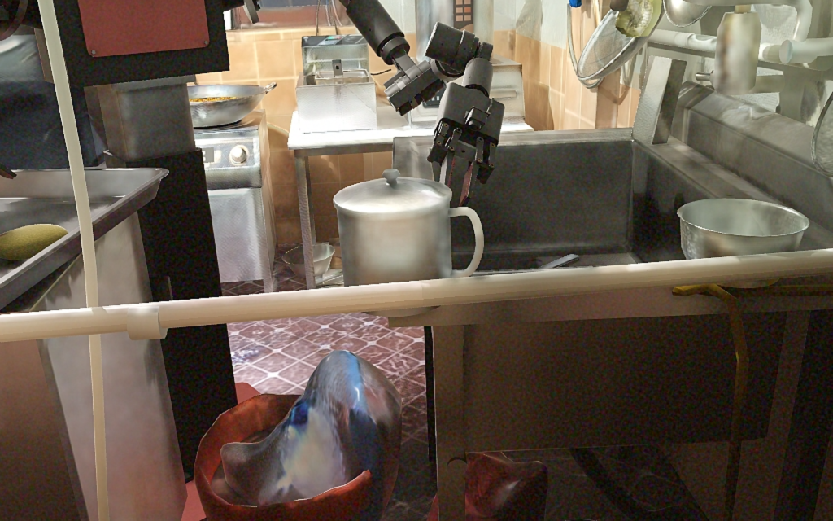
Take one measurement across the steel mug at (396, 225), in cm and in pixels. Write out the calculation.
Physical size ≈ 14.6 cm
Edge pixels: (338, 230), (479, 218)
Apparent size = √((479 - 338)² + (230 - 218)²) = 142 px
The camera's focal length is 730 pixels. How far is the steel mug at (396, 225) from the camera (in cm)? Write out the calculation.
Distance = focal length · physical size / apparent size = 730 · 14.6 / 142 = 75.1 cm
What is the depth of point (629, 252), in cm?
149.6
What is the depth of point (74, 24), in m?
1.29
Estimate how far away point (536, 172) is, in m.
1.49
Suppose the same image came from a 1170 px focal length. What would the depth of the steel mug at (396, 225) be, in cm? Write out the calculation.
Distance = focal length · physical size / apparent size = 1170 · 14.6 / 142 = 120.3 cm
